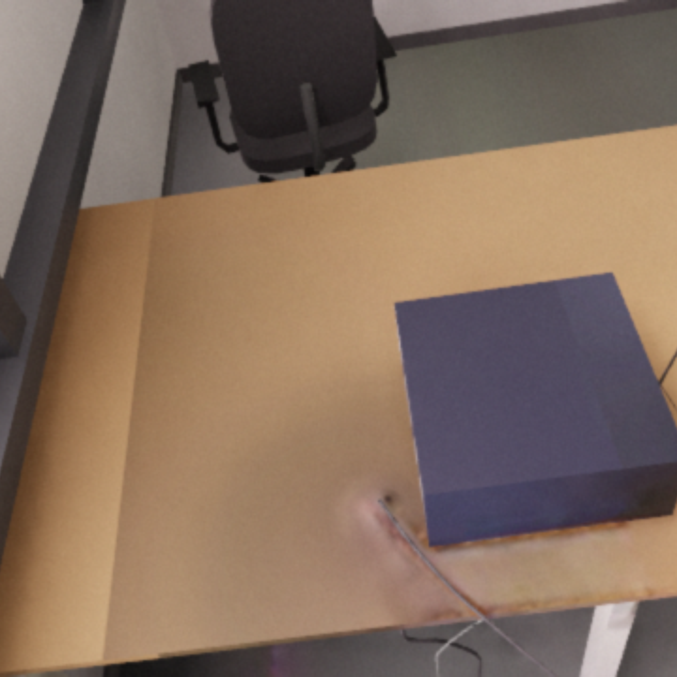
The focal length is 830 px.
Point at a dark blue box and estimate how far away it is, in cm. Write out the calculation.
Position in the image: (499, 390)
Edges: (412, 425), (661, 390)
Span in the image = sqrt((661 - 412)^2 + (425 - 390)^2) = 251 px
Actual span: about 41.3 cm
Depth = focal length * actual span / span in the image = 830 * 41.3 / 251 = 136.6 cm
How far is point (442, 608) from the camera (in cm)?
133.8
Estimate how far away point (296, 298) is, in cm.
184.6
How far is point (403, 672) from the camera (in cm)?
201.8
